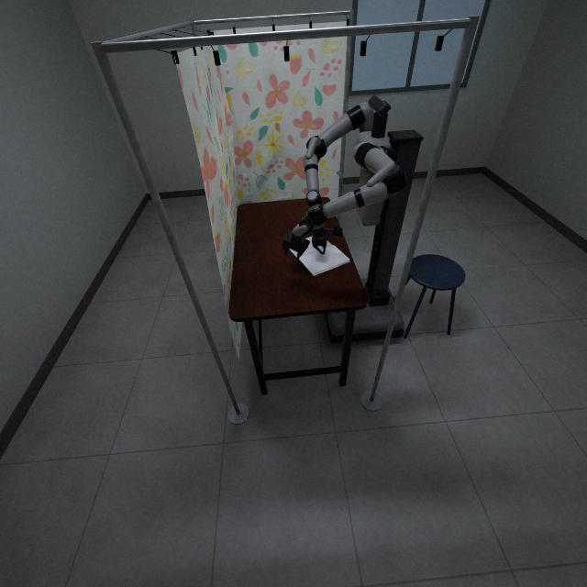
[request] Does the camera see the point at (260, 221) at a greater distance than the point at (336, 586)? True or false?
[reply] True
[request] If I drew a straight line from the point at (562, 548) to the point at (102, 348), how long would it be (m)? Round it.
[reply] 2.7 m
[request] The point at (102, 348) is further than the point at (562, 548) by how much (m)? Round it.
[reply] 0.9 m
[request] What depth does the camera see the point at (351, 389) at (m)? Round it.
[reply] 1.8 m
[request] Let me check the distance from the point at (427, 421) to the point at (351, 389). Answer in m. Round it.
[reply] 0.4 m
